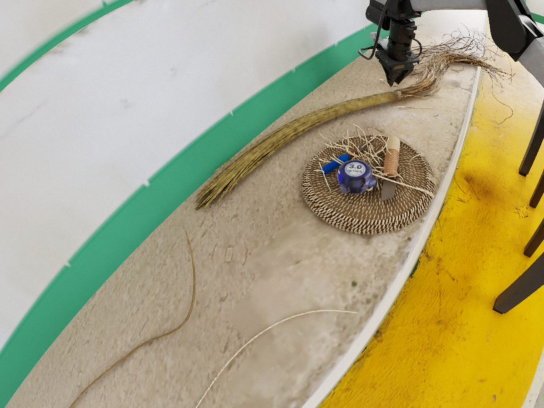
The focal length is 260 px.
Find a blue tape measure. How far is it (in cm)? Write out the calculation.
Pixel: (360, 175)
Endpoints: (337, 180), (373, 172)
Size in pixels = sqrt((373 - 337)^2 + (180 - 172)^2) = 37 px
True size ≈ 5.9 cm
Depth = focal length * true size / size in pixels = 260 * 5.9 / 37 = 41.5 cm
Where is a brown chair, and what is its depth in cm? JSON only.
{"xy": [540, 234], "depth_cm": 47.8}
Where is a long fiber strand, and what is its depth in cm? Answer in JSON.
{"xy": [193, 294], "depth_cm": 31.6}
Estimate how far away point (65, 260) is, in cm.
37.5
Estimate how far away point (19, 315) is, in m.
0.309
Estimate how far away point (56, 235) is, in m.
0.350
